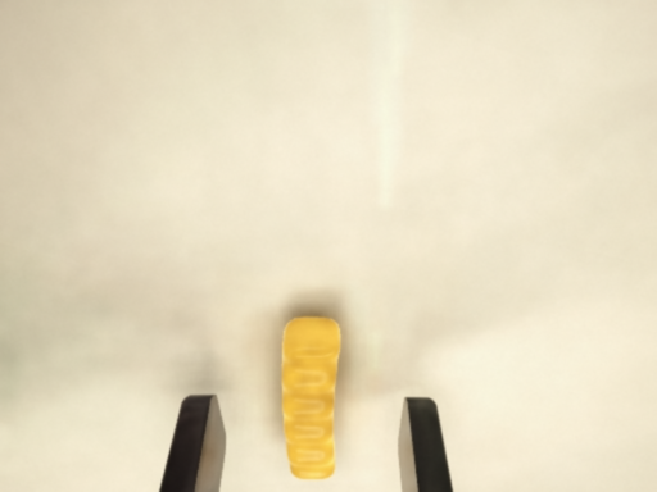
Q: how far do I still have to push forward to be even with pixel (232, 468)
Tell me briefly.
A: 0.8 cm in the pointing direction.
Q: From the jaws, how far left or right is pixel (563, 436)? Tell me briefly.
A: Close to 7.0 cm right.
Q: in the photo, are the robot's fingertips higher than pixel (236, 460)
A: Yes.
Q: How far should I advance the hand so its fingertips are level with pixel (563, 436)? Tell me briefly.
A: 0.8 cm or so.
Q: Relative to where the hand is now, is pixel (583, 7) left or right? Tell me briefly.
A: Right, judging by the image.
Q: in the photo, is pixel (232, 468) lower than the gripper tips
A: Yes.
